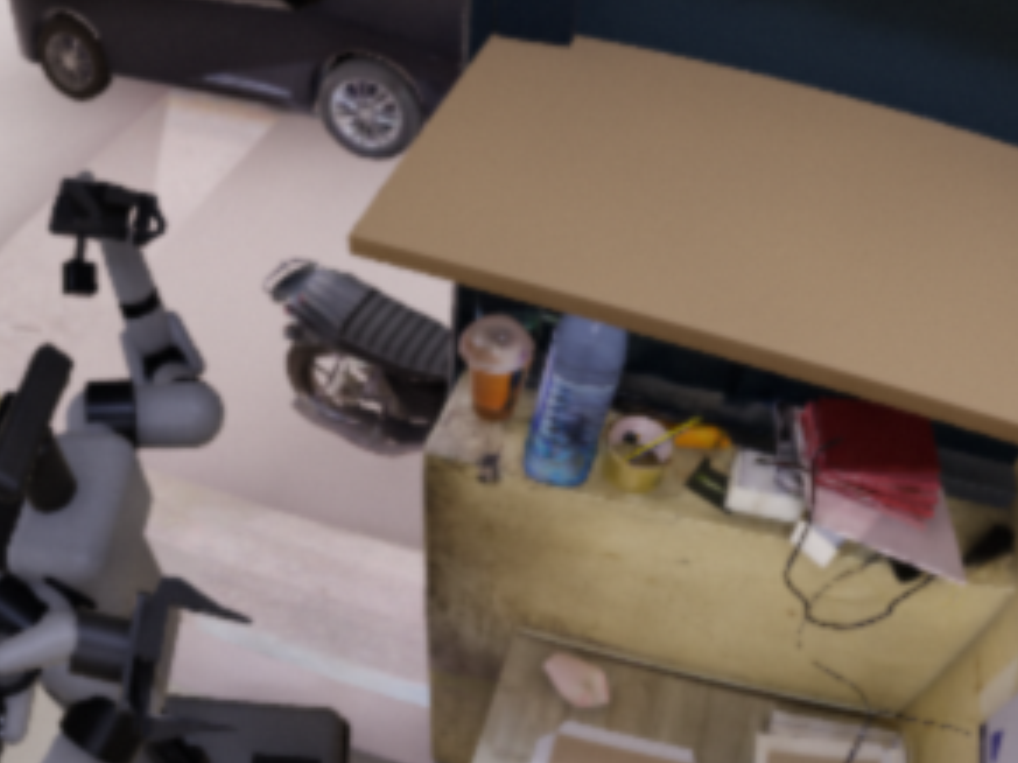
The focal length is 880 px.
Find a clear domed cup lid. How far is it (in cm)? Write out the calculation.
Location: (502, 355)
Endpoints: (458, 344), (534, 344)
Span in the image = 534 - 458 = 76 px
Real span ≈ 9.0 cm
Depth = focal length × real span / span in the image = 880 × 9.0 / 76 = 104.2 cm
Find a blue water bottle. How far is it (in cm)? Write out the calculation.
Location: (599, 344)
Endpoints: (538, 393), (608, 413)
Span in the image = √((608 - 538)² + (413 - 393)²) = 73 px
Real span ≈ 8.0 cm
Depth = focal length × real span / span in the image = 880 × 8.0 / 73 = 96.4 cm
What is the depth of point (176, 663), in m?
2.049
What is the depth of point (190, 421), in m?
1.004
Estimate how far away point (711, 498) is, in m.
1.065
